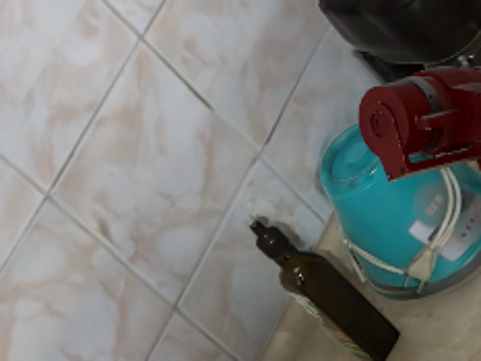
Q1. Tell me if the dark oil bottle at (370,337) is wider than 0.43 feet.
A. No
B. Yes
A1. A. No

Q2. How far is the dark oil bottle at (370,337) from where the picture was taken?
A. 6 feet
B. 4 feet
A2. A. 6 feet

